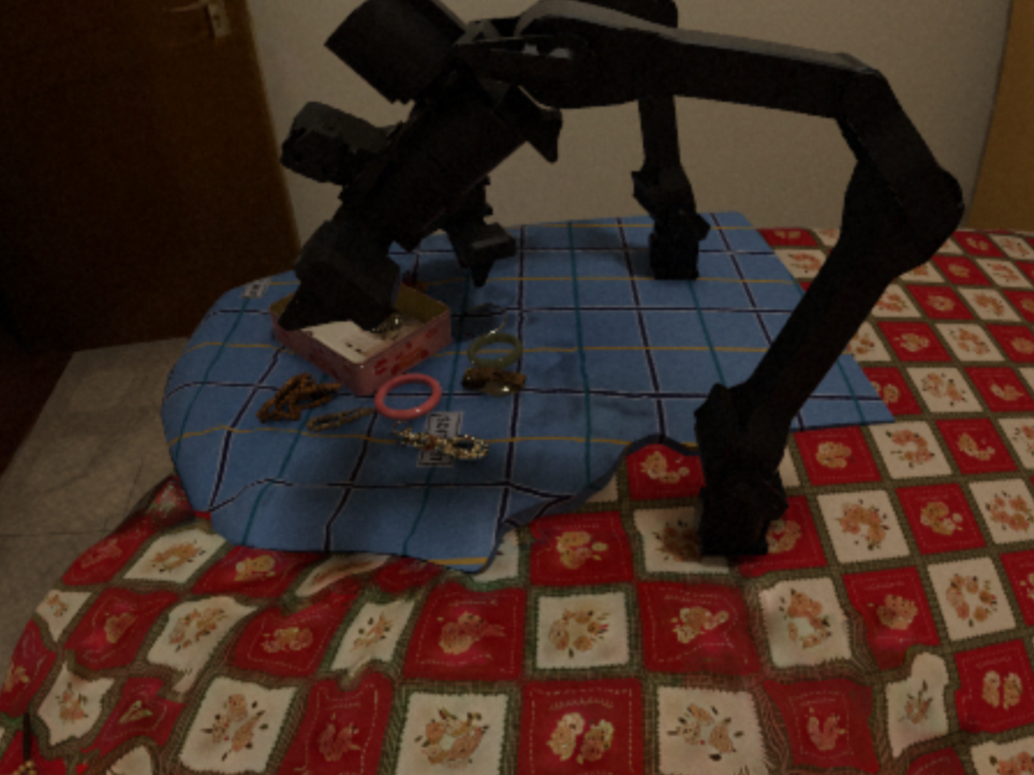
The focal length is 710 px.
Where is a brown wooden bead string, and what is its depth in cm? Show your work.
Pixel: (304, 387)
Edges: (259, 419), (324, 381)
Apparent span = √((324 - 259)² + (419 - 381)²) = 75 px
Physical span ≈ 8.8 cm
Distance from the camera = focal length · physical span / apparent span = 710 · 8.8 / 75 = 83.3 cm
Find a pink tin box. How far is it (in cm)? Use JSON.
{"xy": [320, 352], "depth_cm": 85.8}
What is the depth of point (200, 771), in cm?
50.2
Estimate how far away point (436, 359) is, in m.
0.88
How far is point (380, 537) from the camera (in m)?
0.67
